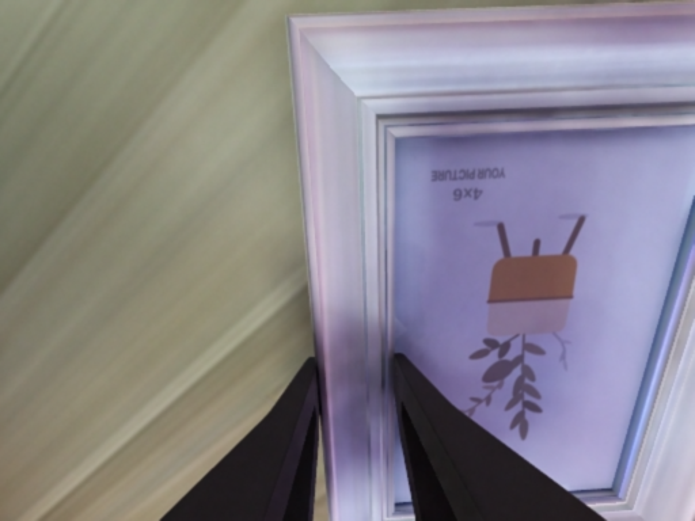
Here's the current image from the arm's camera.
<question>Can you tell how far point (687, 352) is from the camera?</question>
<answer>10.5 cm</answer>
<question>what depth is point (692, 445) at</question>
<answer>11.5 cm</answer>
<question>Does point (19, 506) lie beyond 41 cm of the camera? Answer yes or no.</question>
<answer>no</answer>
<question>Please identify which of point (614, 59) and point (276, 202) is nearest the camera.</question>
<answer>point (614, 59)</answer>
